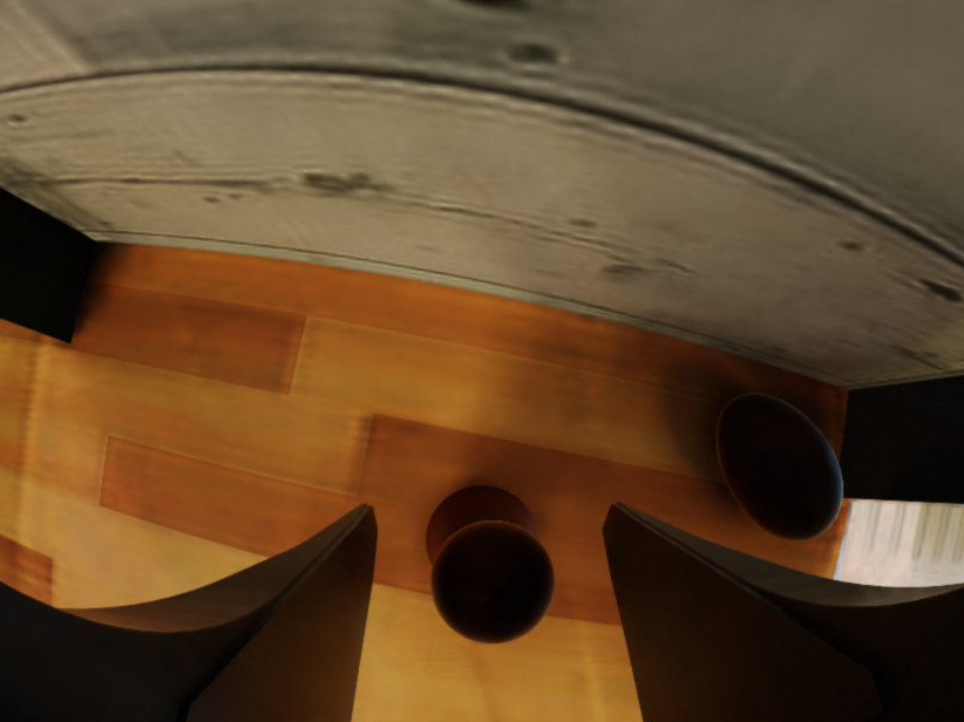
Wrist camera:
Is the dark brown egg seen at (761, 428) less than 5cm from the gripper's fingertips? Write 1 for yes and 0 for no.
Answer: 0
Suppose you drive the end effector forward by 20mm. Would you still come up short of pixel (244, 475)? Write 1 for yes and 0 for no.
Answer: 1
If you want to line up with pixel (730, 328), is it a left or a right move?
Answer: My answer: right.
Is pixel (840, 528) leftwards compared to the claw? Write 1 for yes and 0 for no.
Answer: 0
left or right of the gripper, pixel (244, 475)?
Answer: Left.
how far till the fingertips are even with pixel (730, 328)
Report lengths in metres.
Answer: Approx. 0.061m.
